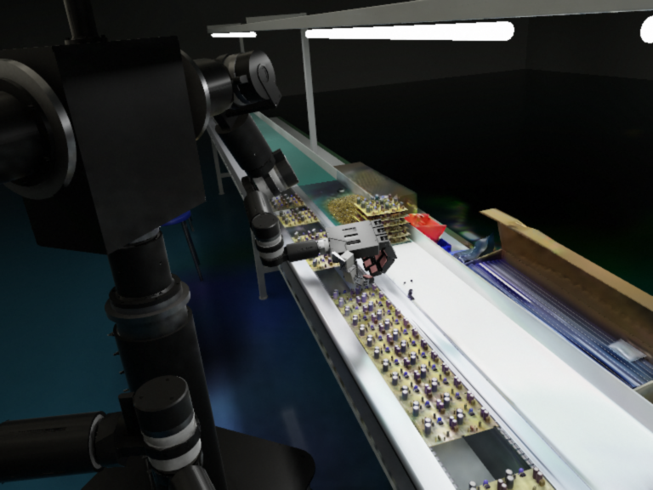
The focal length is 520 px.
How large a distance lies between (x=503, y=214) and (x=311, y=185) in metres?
1.222

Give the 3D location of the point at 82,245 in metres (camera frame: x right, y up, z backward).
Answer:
(-0.431, -0.001, -0.915)

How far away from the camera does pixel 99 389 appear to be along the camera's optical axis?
251.0 centimetres

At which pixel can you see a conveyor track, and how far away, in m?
(382,425), 0.994 m

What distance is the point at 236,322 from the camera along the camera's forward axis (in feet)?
9.788

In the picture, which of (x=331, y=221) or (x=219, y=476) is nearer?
(x=219, y=476)

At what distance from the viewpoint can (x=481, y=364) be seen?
3.744 feet

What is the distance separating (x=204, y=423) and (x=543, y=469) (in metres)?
0.737

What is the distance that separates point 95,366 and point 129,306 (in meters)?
1.895

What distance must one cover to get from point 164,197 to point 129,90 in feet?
0.689

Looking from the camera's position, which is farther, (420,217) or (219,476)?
(420,217)

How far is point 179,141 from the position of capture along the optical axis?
1044mm

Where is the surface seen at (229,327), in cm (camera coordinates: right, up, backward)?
(-54.7, -47.0, -293.8)

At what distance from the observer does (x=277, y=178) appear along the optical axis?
1572 millimetres

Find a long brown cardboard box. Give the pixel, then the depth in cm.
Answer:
(584, 279), 120.3 cm

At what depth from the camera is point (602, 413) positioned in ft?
3.216

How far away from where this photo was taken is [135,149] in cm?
93.6

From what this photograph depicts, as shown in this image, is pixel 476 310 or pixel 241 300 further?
pixel 241 300

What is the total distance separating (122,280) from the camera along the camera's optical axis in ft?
3.430

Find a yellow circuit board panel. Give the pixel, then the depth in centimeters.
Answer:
(360,305), 141.6 centimeters
